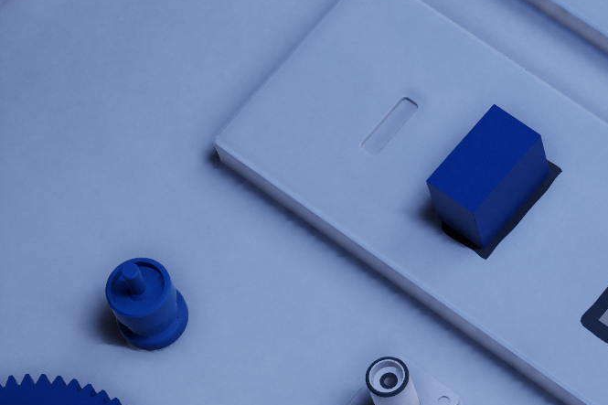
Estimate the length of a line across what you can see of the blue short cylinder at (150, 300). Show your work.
Real span ≈ 1.3 cm
Edge pixels: (116, 318), (176, 288)
Span in pixels = sqrt((176 - 116)^2 + (318 - 288)^2) = 67 px
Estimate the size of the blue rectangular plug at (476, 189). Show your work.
Real span ≈ 2.6 cm
Edge pixels: (447, 223), (530, 128)
Span in pixels = sqrt((530 - 447)^2 + (223 - 128)^2) = 126 px
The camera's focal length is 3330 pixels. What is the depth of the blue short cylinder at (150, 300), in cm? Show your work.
Distance from the camera = focal length * real span / span in pixels = 3330 * 1.3 / 67 = 64.6 cm
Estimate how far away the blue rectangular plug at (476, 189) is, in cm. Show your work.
Distance from the camera = focal length * real span / span in pixels = 3330 * 2.6 / 126 = 68.7 cm
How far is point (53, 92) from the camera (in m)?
0.690
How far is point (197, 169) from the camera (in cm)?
67.7
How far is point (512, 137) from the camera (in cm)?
64.2
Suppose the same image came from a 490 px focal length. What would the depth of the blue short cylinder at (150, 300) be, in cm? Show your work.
Distance from the camera = focal length * real span / span in pixels = 490 * 1.3 / 67 = 9.5 cm
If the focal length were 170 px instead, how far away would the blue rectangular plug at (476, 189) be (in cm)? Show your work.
Distance from the camera = focal length * real span / span in pixels = 170 * 2.6 / 126 = 3.5 cm
